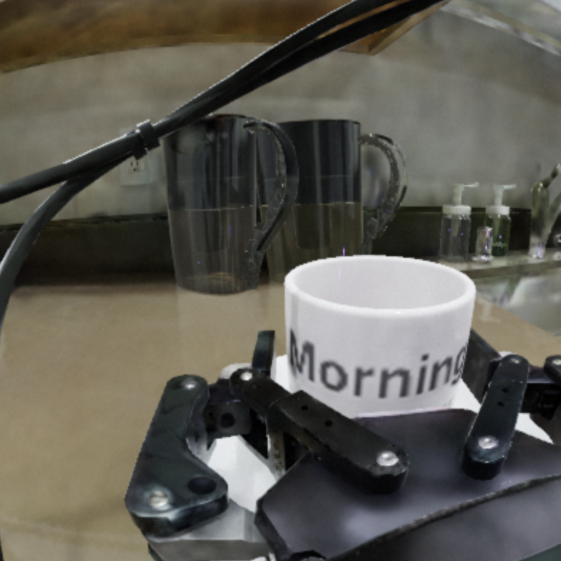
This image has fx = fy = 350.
From the camera, the soap dispenser @ [497, 224] is more distant than the surface at [383, 409] by 540 mm.
The camera is separated from the surface at [63, 9] by 338 mm.
In the real scene, the soap dispenser @ [497, 224] and the surface at [383, 409] are separated by 719 mm, point to point.
The actual distance between the surface at [163, 423] and the surface at [232, 32] is close to 662 mm.
The range from the camera to the surface at [143, 135] is 87 mm.
